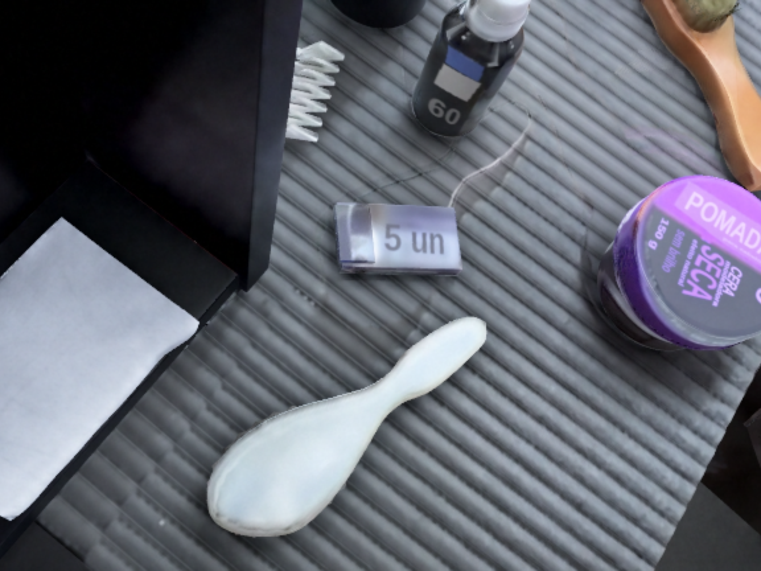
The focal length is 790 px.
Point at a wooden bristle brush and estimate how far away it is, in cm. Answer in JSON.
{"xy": [702, 28], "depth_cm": 40.6}
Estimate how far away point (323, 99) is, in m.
0.384
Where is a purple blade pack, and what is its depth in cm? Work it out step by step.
Pixel: (415, 242)
Opposite edges: (334, 237), (458, 241)
Apparent span = sqrt((458 - 334)^2 + (241 - 237)^2) = 124 px
Actual span: about 5.7 cm
Depth = focal length * actual span / apparent span = 790 * 5.7 / 124 = 36.3 cm
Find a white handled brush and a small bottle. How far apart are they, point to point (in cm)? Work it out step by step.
White handled brush: at (270, 476), depth: about 29.4 cm
Small bottle: at (455, 106), depth: about 35.5 cm
Gap in the image plane: about 17.0 cm
Depth gap = 35.5 - 29.4 = 6.1 cm
Total distance = sqrt(gap in the image plane^2 + depth gap^2) = sqrt(17.0^2 + 6.1^2) = 18.1 cm
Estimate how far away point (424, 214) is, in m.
0.361
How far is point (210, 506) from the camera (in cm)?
28.3
